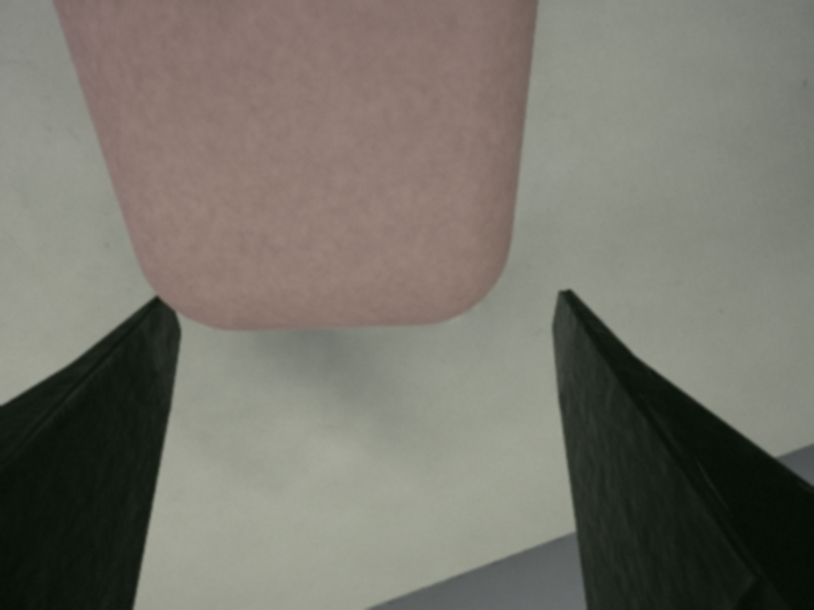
What forward advance puts the fingertips level with the spot at pixel 770,329 (centimetres)? 14
What forward advance puts the fingertips level with the spot at pixel 77,119 (centimetres)? 12
What forward advance puts the fingertips level with the spot at pixel 647,205 (centimetres)? 14
In the wrist view, how should the gripper be shifted to sit in line with the spot at pixel 77,119 (centimetres)? Count right and up as positive. (-14, +3)
The spot at pixel 647,205 on the left side of the tool? No.
Where does the spot at pixel 770,329 sit laterally compared with the fingertips (centimetres)? Positive means right. +23
